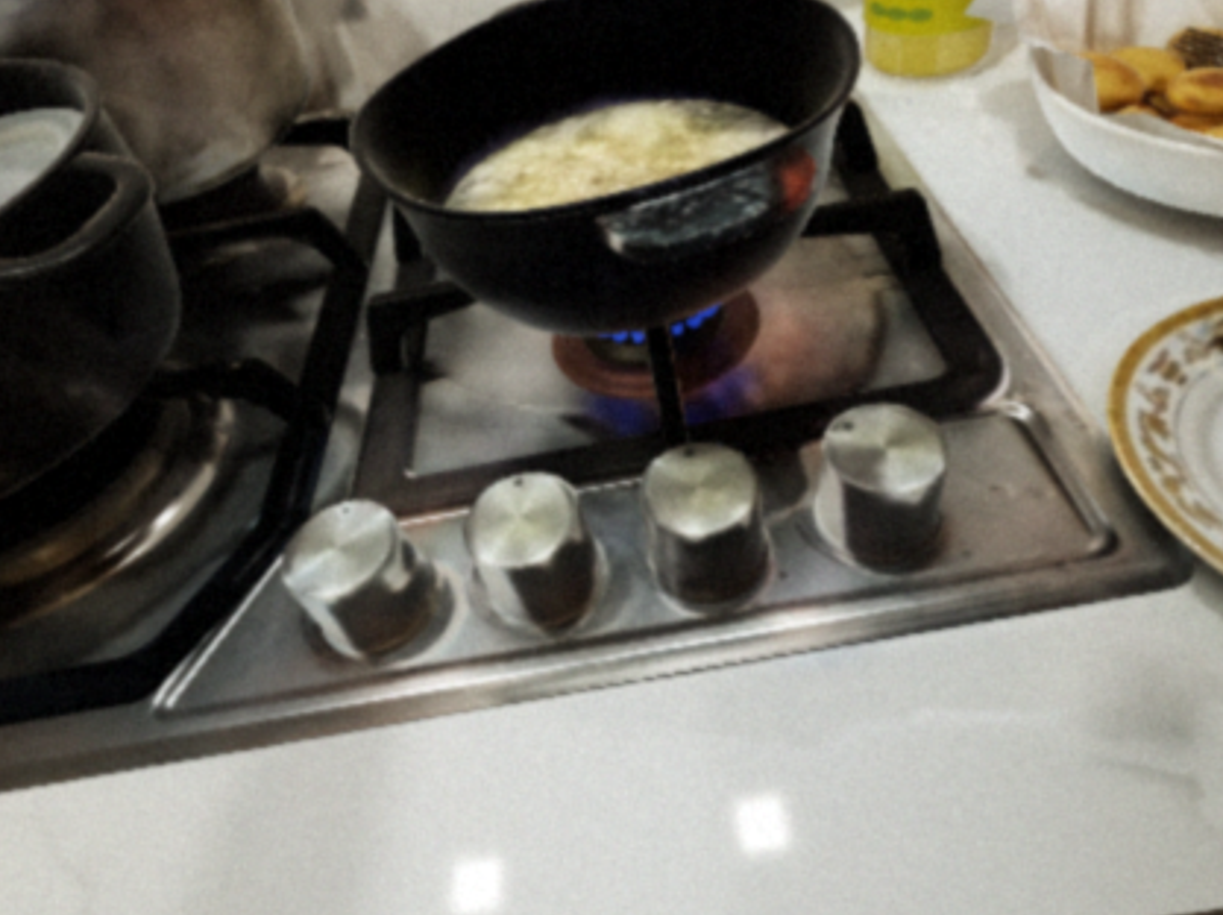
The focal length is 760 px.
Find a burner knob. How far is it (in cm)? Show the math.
Pixel: (388, 576)
Opposite edges: (314, 516), (410, 641)
Apparent size = sqrt((410 - 314)^2 + (641 - 516)^2) = 158 px
Physical size: about 5.2 cm
Distance from the camera = focal length * physical size / apparent size = 760 * 5.2 / 158 = 25.0 cm
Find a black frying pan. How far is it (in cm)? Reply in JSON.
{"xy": [728, 95], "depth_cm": 34.0}
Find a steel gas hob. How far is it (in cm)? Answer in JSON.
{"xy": [1071, 532], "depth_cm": 24.8}
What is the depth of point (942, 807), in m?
0.202
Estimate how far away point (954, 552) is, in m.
0.250
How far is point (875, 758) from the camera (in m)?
0.213
